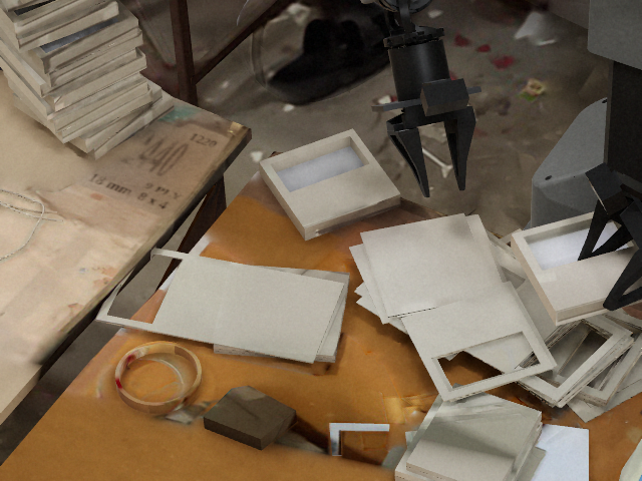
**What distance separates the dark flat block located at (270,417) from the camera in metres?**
2.57 meters

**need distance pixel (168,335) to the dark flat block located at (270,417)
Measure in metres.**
0.17 meters

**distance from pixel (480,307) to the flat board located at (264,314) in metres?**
0.23 meters

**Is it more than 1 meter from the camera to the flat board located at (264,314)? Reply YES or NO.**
YES

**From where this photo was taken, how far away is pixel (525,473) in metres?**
2.53 meters

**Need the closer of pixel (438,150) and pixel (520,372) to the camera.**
pixel (520,372)

